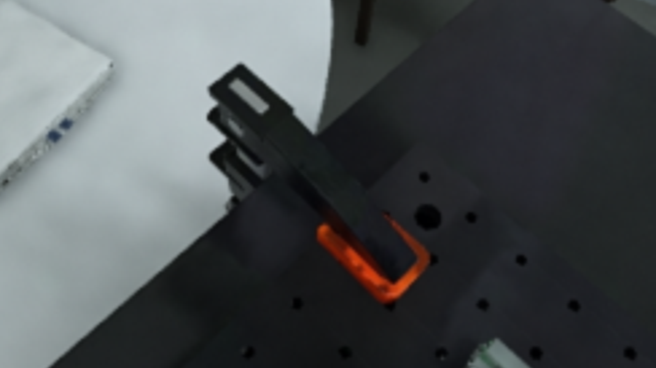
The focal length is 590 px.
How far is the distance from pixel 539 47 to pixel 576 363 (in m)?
0.157

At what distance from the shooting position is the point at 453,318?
9.08 inches

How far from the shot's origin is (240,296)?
24.0 centimetres

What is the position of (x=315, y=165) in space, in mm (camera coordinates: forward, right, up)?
(216, -5, 7)

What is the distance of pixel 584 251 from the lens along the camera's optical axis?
0.260 m

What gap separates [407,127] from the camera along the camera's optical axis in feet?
0.911

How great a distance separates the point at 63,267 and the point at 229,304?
0.916ft

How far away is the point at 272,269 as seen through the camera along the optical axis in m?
0.245

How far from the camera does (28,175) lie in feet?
1.598

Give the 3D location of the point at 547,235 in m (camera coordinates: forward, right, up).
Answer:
(0.262, 0.095, -0.022)

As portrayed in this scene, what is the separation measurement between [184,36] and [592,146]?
39.9 cm

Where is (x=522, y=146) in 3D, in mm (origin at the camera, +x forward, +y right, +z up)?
(279, 90, 18)

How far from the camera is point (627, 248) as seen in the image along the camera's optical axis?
26.2 cm

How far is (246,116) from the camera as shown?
21.6 centimetres

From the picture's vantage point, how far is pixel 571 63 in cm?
30.0

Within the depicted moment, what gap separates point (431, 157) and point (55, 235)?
0.344 m
